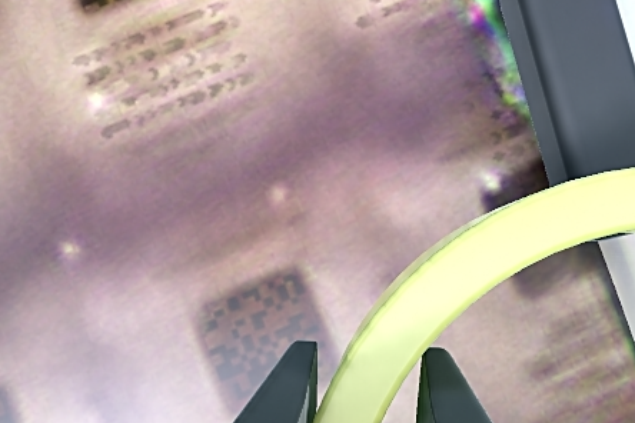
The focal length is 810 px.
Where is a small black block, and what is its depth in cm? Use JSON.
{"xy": [558, 15], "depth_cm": 15.5}
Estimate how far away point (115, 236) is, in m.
0.173
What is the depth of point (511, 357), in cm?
17.0
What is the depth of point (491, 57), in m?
0.177
